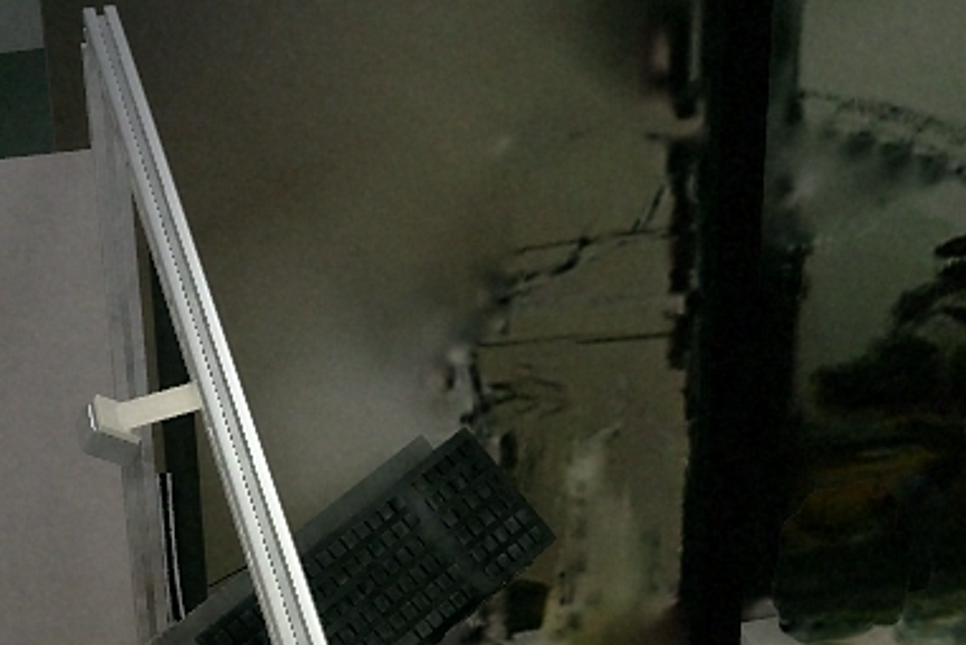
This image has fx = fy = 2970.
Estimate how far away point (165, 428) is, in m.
2.955
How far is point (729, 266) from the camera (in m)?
3.736
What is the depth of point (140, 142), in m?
2.510
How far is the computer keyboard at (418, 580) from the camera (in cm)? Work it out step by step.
Actual span ≈ 15.7 cm
Opposite edges: (359, 508), (455, 625)
Apparent span = sqrt((455 - 359)^2 + (625 - 508)^2) = 151 px
Depth = focal length * actual span / apparent span = 2970 * 15.7 / 151 = 308.8 cm
